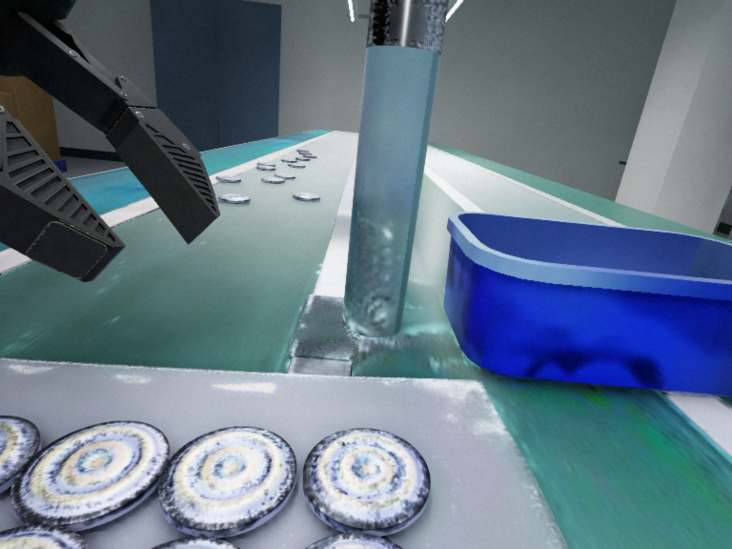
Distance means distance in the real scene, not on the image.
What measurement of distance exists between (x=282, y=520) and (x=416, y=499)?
0.046 m

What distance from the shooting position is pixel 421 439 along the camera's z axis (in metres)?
0.183

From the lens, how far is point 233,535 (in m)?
0.132

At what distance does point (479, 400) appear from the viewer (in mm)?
211

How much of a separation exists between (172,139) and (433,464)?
21.8 cm

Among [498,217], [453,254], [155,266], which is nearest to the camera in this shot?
[453,254]

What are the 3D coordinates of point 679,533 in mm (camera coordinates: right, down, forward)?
(120, 99, 161)

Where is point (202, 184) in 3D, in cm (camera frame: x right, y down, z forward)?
(-9.3, -5.1, 23.9)

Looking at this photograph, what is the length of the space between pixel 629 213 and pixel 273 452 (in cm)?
106.3

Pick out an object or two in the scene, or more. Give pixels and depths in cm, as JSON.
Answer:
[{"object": "blue parts bin", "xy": [571, 276], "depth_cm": 21.8}]

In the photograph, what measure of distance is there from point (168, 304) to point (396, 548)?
0.239m

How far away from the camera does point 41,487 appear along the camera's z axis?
13.6 centimetres

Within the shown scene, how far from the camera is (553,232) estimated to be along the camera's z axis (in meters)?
0.341

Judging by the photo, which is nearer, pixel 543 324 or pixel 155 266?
pixel 543 324

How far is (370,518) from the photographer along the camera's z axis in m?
0.136

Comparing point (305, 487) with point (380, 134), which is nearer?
point (305, 487)

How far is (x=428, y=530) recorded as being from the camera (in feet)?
0.465

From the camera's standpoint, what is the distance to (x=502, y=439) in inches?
7.31
